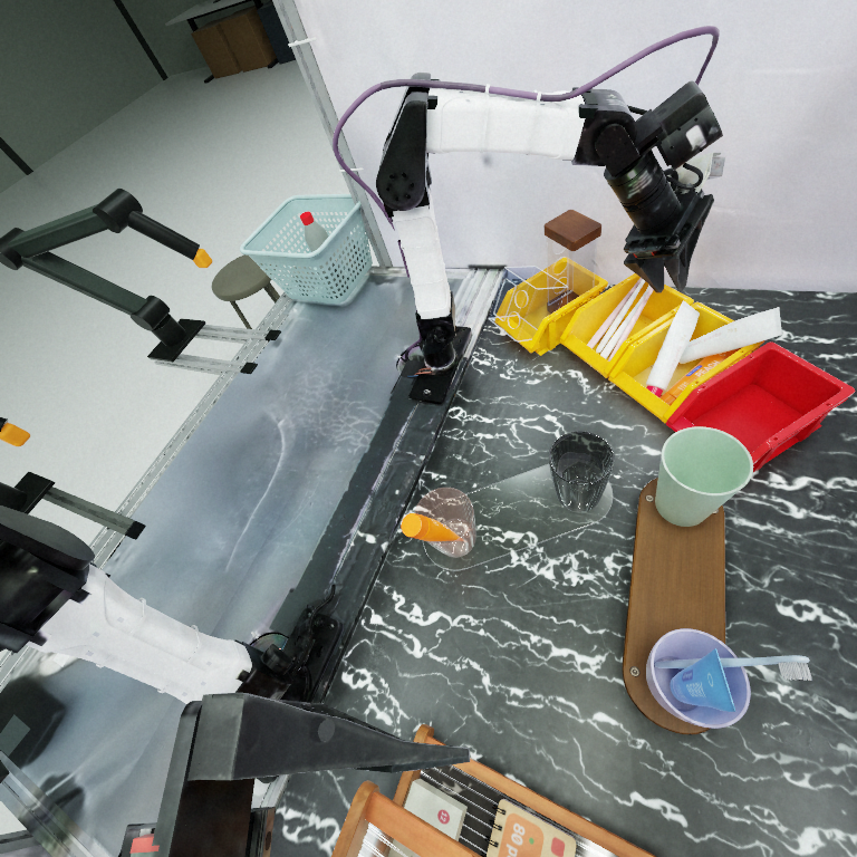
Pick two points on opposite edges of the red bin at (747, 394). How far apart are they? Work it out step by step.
True size ≈ 14.2 cm
Edge pixels: (732, 364), (787, 448)
Size in pixels = √((787 − 732)² + (448 − 364)²) = 100 px
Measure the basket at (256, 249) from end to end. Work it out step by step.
True size ≈ 29.3 cm
Edge pixels: (278, 206), (359, 281)
Size in pixels = √((359 − 278)² + (281 − 206)²) = 110 px
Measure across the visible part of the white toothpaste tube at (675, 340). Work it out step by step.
True size ≈ 14.3 cm
Edge pixels: (656, 386), (691, 306)
Size in pixels = √((691 − 656)² + (386 − 306)²) = 87 px
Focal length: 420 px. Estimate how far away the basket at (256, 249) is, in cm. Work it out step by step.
Depth = focal length × true size / size in pixels = 420 × 29.3 / 110 = 111.9 cm
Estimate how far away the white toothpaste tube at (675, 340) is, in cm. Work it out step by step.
Depth = focal length × true size / size in pixels = 420 × 14.3 / 87 = 69.0 cm
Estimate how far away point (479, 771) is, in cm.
47.0
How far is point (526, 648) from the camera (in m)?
0.549
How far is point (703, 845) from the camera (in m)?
0.417
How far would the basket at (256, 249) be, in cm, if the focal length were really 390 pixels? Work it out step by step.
Depth = focal length × true size / size in pixels = 390 × 29.3 / 110 = 103.9 cm
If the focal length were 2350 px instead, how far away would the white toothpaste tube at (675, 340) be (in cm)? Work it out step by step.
Depth = focal length × true size / size in pixels = 2350 × 14.3 / 87 = 386.3 cm
